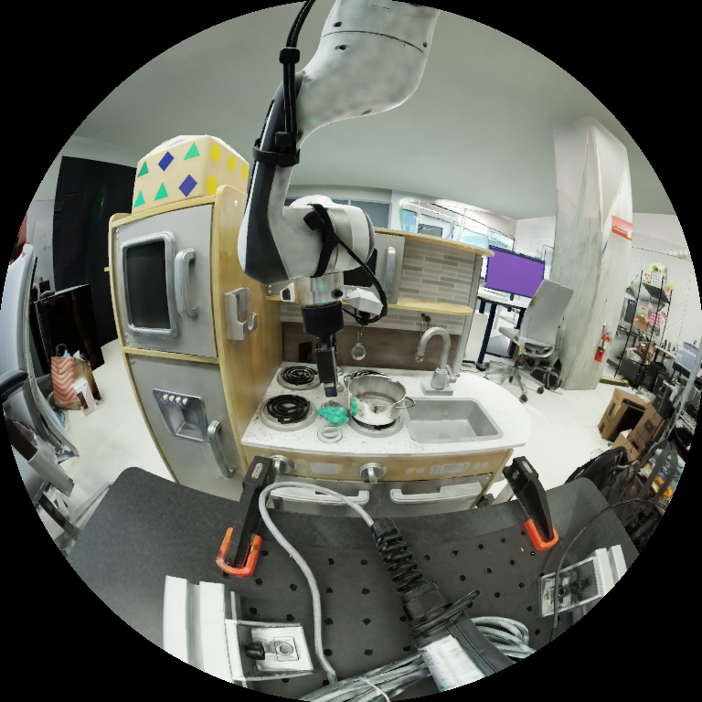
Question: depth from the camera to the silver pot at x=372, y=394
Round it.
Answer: 60 centimeters

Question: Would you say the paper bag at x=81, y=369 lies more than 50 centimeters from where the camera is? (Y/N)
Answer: Y

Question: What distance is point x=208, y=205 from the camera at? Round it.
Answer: 27 centimeters

